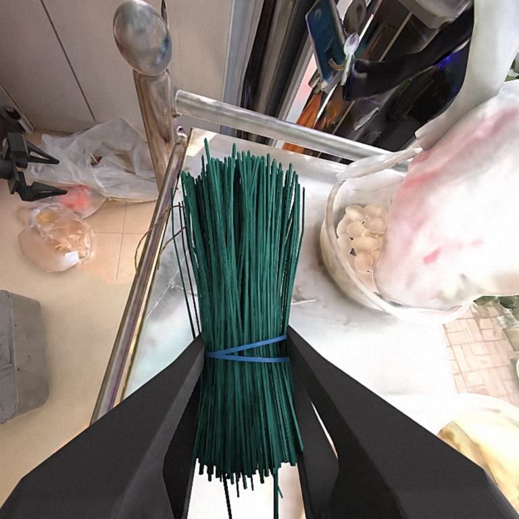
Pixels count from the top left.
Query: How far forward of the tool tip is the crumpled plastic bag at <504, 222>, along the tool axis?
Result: That'd be 2.5 cm.
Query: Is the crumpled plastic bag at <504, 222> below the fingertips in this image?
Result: No.
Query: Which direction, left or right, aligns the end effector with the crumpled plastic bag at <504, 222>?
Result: Right!
